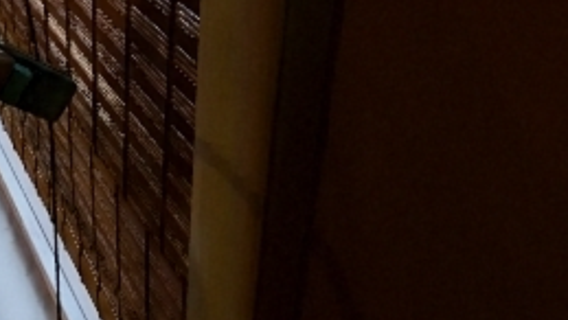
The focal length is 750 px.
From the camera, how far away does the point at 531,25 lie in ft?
0.462

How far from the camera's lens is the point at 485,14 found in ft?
0.491

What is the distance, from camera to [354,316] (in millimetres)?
215

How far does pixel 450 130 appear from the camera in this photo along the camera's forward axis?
0.165 meters

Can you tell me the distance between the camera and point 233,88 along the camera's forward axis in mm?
210

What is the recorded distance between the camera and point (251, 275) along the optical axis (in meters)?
0.230

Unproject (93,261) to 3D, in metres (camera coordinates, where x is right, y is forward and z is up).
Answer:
(-0.164, 0.638, -0.087)

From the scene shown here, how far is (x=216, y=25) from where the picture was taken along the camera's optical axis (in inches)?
8.26

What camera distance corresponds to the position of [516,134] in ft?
0.493

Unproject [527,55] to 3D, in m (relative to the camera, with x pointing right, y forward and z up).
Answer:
(0.045, 0.143, 0.020)

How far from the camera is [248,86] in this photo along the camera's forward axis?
204 mm

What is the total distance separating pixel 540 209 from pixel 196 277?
0.142 m

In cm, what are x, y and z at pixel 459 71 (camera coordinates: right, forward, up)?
(3.6, 15.9, 1.9)
